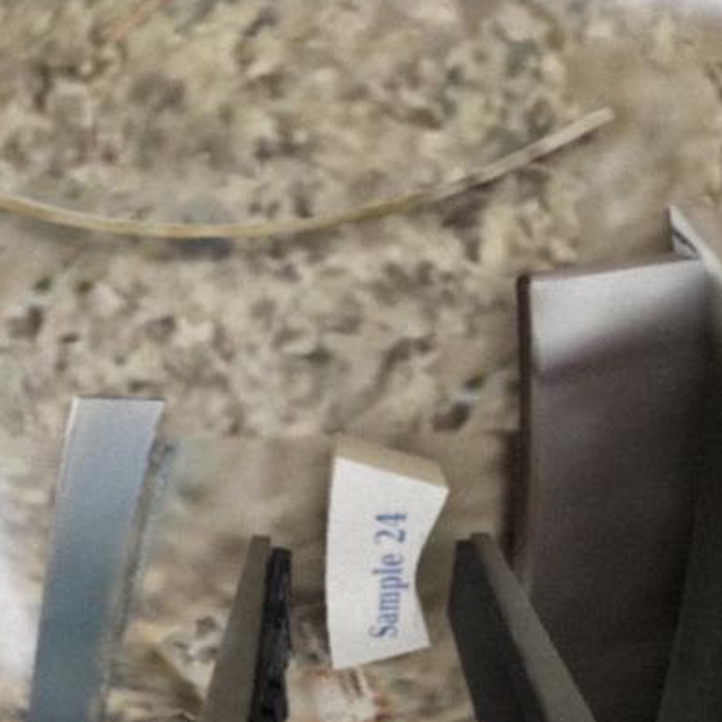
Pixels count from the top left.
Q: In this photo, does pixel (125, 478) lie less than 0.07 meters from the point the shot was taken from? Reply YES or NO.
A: NO
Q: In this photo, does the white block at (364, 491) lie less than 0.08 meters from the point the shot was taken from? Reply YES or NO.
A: NO
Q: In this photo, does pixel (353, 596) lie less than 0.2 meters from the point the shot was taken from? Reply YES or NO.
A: YES
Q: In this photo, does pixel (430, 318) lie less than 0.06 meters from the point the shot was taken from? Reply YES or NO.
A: NO
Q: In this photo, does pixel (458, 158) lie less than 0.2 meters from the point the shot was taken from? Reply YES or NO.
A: YES
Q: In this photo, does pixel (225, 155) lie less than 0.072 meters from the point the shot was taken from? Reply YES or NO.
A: NO
